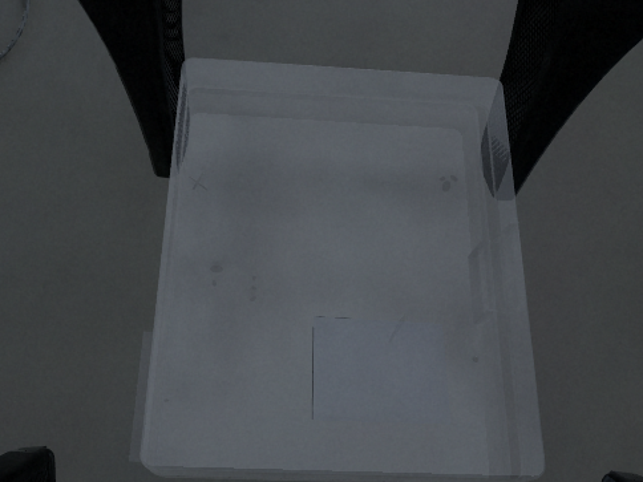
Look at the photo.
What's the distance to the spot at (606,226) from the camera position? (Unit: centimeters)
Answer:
29.6 cm
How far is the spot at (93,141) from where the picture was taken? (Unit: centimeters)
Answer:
28.7 cm
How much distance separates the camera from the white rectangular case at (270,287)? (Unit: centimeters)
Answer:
15.5 cm
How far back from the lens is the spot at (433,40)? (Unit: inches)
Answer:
13.0 in
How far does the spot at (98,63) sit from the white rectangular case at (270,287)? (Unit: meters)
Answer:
0.198 m
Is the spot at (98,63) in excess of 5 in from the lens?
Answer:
Yes
